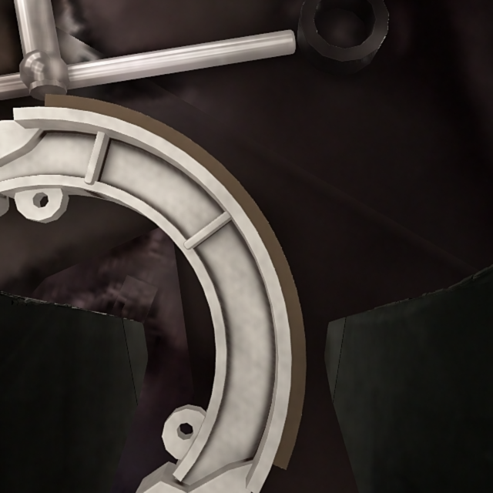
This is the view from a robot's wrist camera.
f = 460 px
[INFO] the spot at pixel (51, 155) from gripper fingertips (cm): 6
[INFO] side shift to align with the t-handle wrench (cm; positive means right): -5
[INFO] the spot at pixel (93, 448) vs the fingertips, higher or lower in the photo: lower
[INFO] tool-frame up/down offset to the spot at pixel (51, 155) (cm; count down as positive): -3
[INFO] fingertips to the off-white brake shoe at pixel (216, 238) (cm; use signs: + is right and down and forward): (-1, -1, +2)
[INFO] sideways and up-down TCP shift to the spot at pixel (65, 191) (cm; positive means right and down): (-5, -2)
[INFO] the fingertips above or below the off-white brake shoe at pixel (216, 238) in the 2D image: below
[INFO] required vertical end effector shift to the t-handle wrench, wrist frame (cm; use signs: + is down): -5
